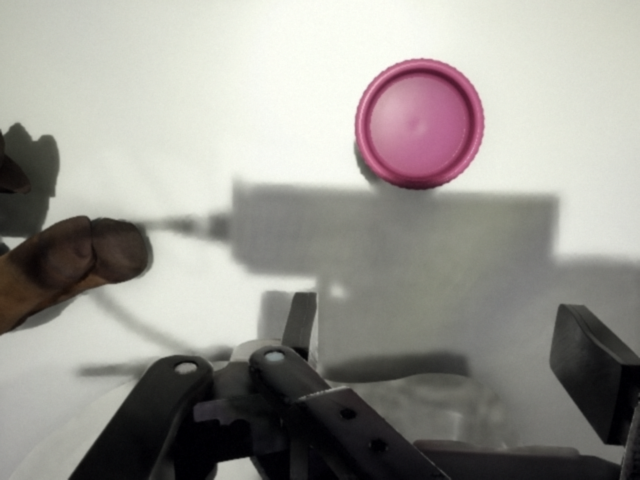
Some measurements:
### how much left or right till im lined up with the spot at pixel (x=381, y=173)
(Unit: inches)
Left 0.5 in

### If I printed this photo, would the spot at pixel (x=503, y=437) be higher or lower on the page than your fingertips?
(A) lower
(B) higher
(A)

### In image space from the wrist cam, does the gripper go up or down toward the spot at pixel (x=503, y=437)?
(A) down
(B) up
(A)

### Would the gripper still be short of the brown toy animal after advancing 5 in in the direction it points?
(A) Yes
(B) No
(B)

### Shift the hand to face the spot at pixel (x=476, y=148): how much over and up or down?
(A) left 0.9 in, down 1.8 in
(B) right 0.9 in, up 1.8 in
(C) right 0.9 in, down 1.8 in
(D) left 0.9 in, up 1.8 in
(B)

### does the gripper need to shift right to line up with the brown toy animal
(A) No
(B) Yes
(A)

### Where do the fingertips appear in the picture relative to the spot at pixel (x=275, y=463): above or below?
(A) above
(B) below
(A)

